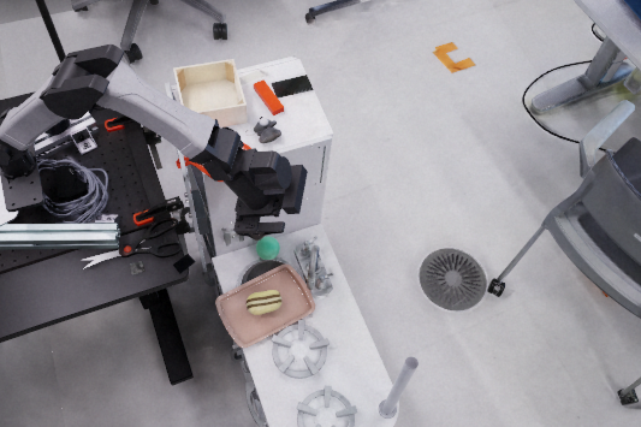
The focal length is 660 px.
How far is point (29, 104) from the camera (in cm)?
110.4
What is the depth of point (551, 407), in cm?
201.1
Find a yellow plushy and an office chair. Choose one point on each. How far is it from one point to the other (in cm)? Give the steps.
Yellow plushy: pixel (260, 304), depth ~ 157.5 cm
Office chair: pixel (135, 17), depth ~ 251.2 cm
Offset across the image ~ 112.8 cm
Depth offset = 251.2 - 157.5 = 93.7 cm
Straight-line distance = sqrt(offset across the image**2 + depth offset**2) = sqrt(112.8**2 + 93.7**2) = 146.6 cm
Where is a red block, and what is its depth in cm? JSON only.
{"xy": [266, 96], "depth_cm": 145.4}
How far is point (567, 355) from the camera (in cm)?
209.8
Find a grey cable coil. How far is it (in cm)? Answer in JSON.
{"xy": [66, 189], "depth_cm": 142.2}
